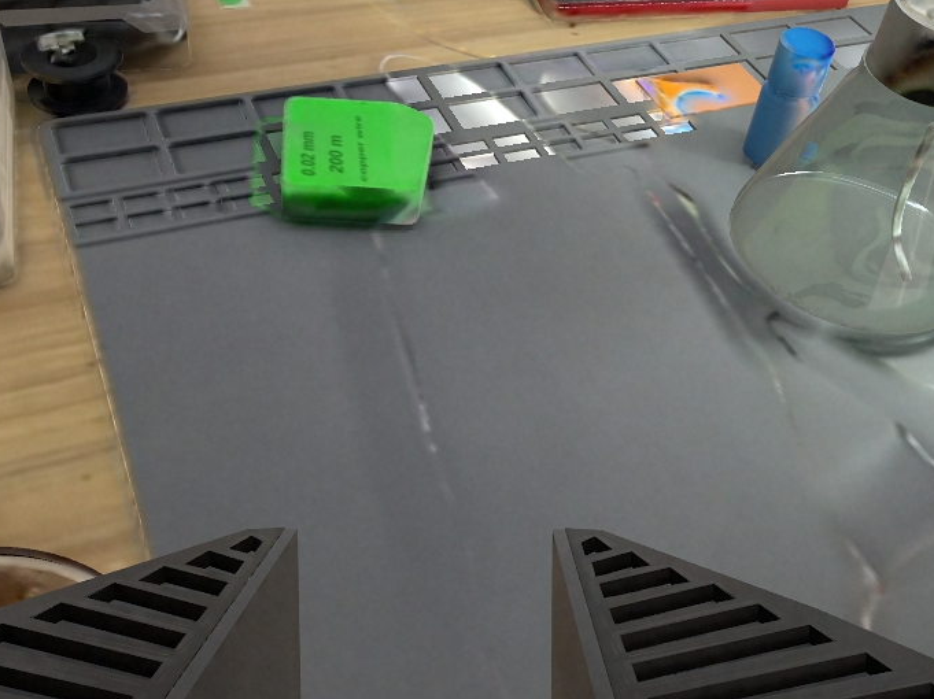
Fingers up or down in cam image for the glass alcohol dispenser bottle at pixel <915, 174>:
up
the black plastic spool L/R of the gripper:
left
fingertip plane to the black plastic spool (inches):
11.1
